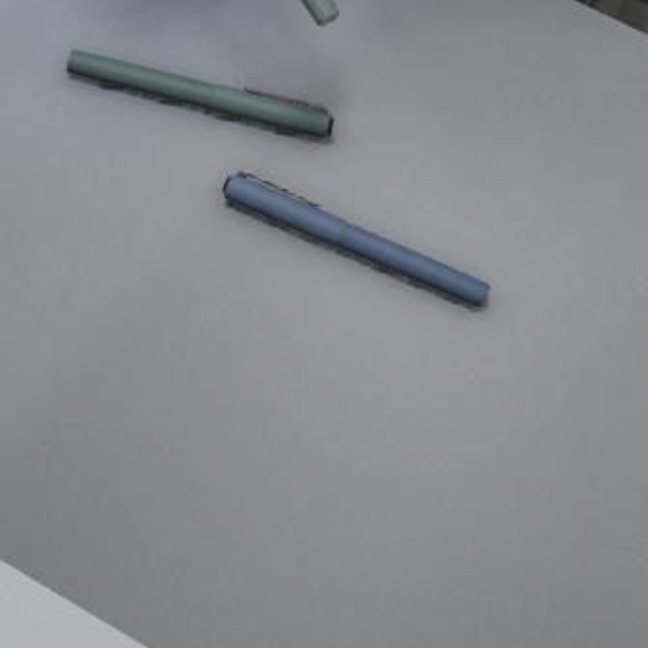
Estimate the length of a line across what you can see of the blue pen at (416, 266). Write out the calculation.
Physical size ≈ 7.7 cm
Opposite edges: (339, 233), (485, 296)
Size in pixels = √((485 - 339)² + (296 - 233)²) = 159 px
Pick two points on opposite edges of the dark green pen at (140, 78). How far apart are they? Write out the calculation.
Physical size ≈ 7.6 cm
Opposite edges: (67, 60), (212, 96)
Size in pixels = √((212 - 67)² + (96 - 60)²) = 149 px
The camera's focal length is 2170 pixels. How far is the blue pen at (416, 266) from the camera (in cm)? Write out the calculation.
Distance = focal length · physical size / size in pixels = 2170 · 7.7 / 159 = 105.1 cm
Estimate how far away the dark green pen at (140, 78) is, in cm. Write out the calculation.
Distance = focal length · physical size / size in pixels = 2170 · 7.6 / 149 = 110.7 cm
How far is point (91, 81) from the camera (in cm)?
111.7
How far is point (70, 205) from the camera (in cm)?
106.4
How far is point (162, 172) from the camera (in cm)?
108.5
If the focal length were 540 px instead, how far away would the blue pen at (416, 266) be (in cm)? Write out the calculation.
Distance = focal length · physical size / size in pixels = 540 · 7.7 / 159 = 26.2 cm
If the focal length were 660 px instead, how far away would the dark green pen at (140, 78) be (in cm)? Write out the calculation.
Distance = focal length · physical size / size in pixels = 660 · 7.6 / 149 = 33.7 cm
